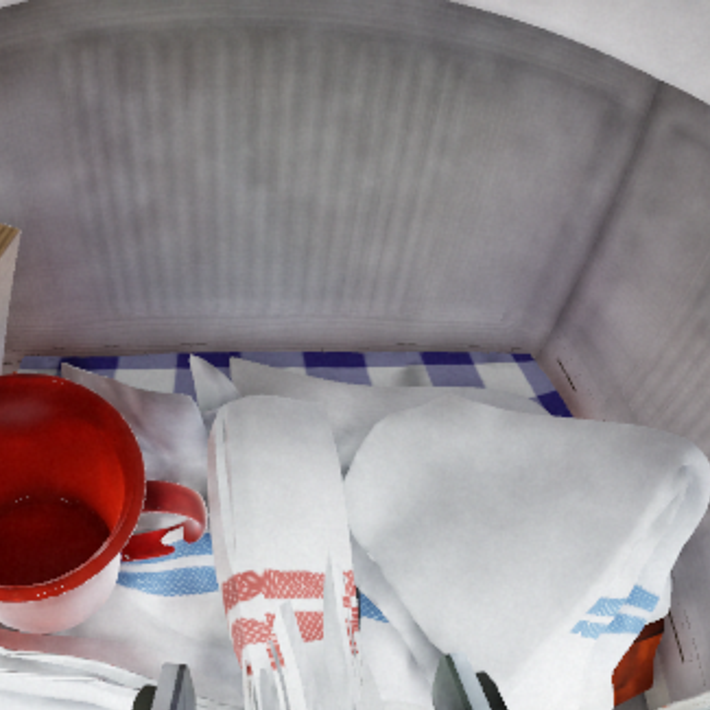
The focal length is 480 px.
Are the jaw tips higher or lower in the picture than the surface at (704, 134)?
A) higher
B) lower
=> B
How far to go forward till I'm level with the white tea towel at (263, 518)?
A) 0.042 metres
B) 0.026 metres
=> A
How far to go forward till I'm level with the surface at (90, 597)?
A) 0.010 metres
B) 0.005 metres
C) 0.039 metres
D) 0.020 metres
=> C
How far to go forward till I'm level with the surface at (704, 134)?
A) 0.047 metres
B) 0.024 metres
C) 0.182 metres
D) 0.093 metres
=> D
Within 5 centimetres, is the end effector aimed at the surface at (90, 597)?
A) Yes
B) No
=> B
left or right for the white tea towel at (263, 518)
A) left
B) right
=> A
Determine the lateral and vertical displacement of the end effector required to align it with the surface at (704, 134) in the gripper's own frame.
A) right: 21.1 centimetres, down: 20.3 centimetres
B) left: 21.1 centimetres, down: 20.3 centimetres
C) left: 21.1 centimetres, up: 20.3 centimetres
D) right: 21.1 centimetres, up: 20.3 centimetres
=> D
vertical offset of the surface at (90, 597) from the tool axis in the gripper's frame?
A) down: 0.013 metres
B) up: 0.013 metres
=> A
